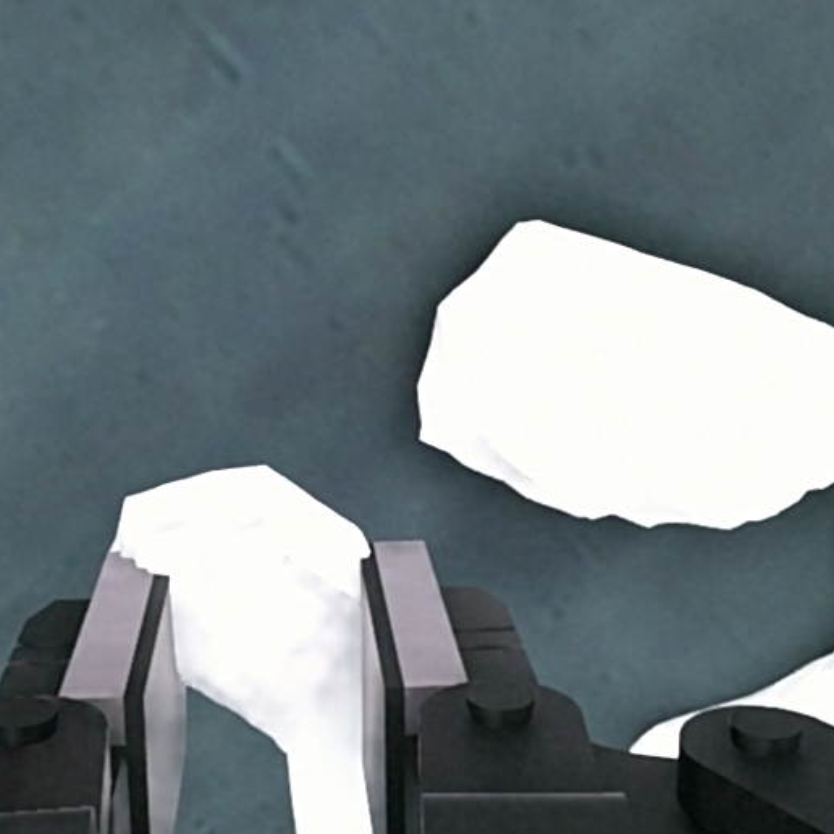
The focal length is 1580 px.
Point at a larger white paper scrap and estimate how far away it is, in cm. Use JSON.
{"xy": [585, 338], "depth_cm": 18.1}
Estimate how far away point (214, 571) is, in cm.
14.7
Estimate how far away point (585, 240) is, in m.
0.182
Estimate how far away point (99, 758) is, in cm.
11.0
